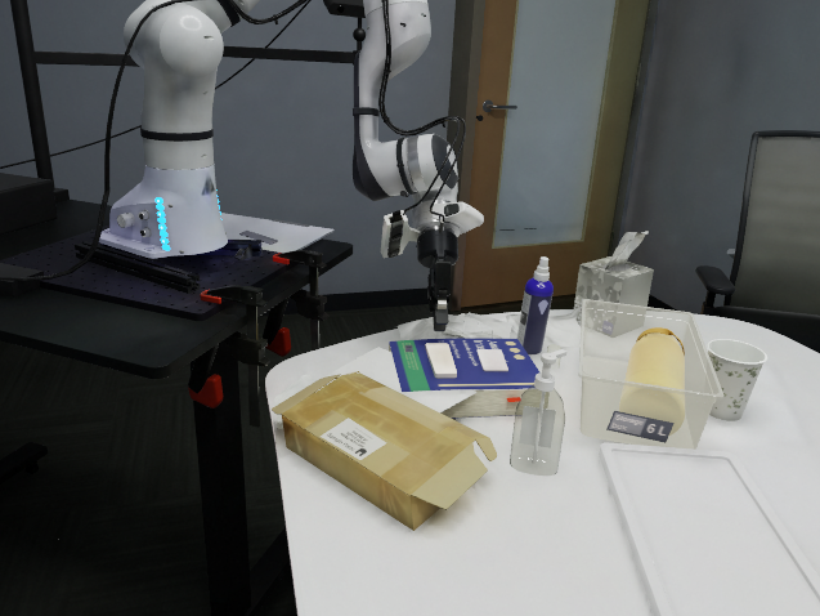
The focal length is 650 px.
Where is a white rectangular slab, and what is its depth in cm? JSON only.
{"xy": [711, 549], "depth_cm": 75.3}
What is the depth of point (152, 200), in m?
1.065
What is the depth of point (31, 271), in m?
1.073
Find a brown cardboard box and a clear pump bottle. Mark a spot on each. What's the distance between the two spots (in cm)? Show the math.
Brown cardboard box: pixel (407, 436), depth ≈ 86.0 cm
Clear pump bottle: pixel (538, 454), depth ≈ 87.2 cm
Difference in the image plane ≈ 17.8 cm
Depth difference = 87.2 − 86.0 = 1.2 cm
Distance = √(difference in the image plane² + depth difference²) = √(17.8² + 1.2²) = 17.8 cm
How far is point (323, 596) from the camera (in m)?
0.680
